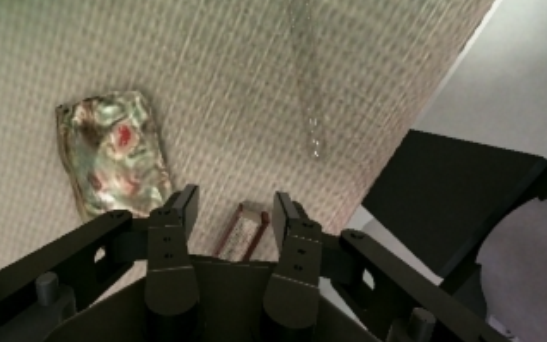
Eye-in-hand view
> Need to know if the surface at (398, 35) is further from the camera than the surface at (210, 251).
no
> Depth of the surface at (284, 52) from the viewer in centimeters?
22.0 cm
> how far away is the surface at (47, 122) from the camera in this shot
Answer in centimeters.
20.7 cm
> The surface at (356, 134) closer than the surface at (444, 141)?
yes
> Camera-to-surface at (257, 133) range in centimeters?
23.6 cm
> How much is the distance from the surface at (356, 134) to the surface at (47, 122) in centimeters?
28.3 cm
